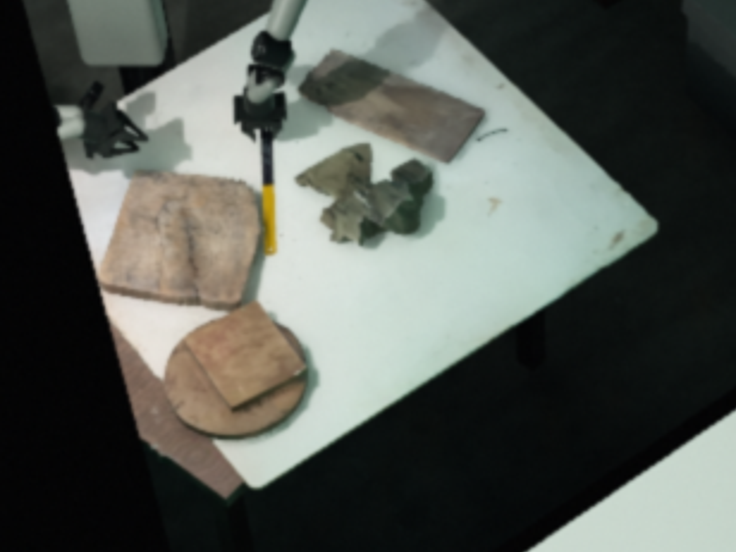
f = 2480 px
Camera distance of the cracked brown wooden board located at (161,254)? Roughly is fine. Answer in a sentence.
The camera's distance to the cracked brown wooden board located at (161,254) comes out to 4.7 m.
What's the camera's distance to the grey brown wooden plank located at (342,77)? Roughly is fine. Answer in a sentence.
The estimated depth of the grey brown wooden plank located at (342,77) from the camera is 5.0 m.
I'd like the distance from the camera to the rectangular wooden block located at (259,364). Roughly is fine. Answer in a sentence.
From where the picture was taken, the rectangular wooden block located at (259,364) is about 4.5 m away.
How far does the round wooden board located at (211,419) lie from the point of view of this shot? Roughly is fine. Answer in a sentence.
The camera sees the round wooden board located at (211,419) at a depth of 4.5 m.
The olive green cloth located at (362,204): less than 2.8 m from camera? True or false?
false
